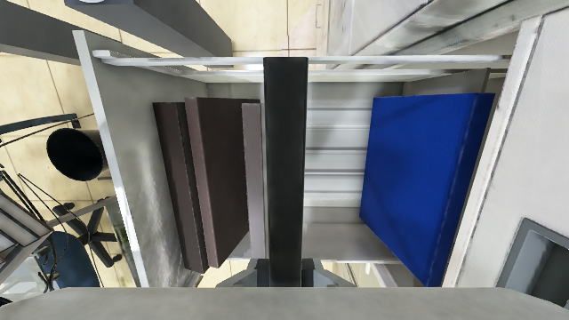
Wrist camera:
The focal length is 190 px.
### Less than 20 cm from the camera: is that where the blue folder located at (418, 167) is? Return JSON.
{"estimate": false}

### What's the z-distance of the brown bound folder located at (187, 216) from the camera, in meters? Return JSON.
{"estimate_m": 0.329}

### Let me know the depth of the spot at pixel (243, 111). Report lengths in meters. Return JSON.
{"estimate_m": 0.277}

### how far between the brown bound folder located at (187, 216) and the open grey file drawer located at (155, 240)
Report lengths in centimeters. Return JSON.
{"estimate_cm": 5.3}

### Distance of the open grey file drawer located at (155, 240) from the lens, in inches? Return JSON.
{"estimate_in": 11.6}

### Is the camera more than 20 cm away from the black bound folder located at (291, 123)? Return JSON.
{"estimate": false}

